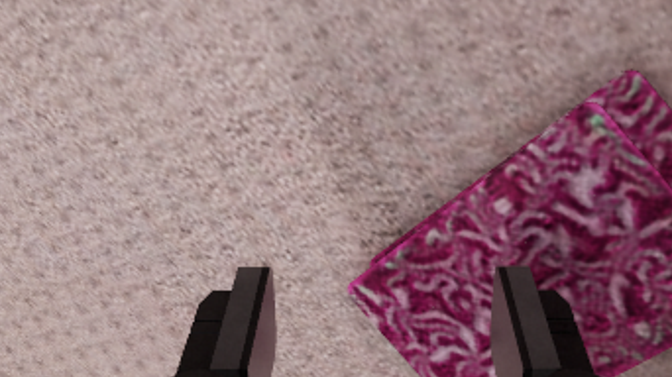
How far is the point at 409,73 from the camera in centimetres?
21.4

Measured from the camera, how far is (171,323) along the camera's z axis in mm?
286

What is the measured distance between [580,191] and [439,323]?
5.4 cm

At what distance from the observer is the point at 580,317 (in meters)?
0.213

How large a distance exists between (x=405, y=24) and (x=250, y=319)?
7.9cm

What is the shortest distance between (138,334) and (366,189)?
106mm

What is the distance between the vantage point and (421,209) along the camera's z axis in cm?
22.8

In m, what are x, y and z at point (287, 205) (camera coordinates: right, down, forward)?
(-0.013, 0.004, 0.246)

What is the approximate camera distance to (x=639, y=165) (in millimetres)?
191

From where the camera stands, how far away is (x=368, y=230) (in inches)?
9.36

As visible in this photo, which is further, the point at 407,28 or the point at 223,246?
the point at 223,246

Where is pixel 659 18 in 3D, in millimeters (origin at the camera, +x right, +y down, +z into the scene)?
(65, -34, 183)

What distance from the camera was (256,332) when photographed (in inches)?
6.64

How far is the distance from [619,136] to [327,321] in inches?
4.06

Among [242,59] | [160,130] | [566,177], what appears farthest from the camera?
[160,130]

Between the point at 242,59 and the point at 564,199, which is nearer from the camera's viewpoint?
the point at 564,199

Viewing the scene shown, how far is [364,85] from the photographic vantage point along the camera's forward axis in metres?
0.220

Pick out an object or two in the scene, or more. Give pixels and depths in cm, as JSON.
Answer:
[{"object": "pink card", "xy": [633, 91], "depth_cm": 18.8}]
